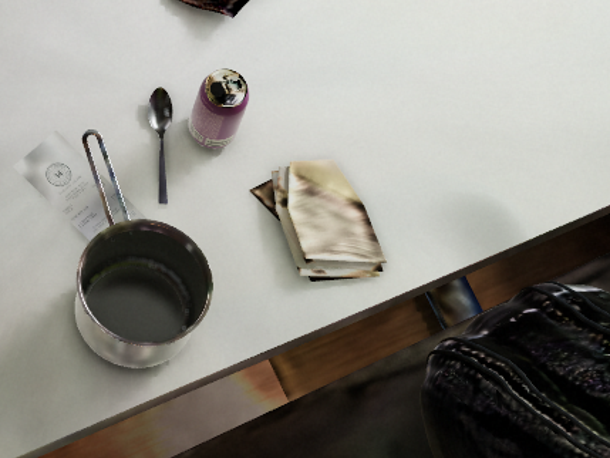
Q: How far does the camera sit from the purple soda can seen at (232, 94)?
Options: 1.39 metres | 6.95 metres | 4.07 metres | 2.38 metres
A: 4.07 metres
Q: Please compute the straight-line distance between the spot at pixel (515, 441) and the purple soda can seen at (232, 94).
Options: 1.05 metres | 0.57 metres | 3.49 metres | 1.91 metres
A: 0.57 metres
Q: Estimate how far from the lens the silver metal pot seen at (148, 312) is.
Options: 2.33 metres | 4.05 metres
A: 4.05 metres
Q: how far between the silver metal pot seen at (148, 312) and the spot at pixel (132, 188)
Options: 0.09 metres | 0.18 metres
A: 0.18 metres
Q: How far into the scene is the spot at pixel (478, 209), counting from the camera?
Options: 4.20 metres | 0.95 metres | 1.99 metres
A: 4.20 metres
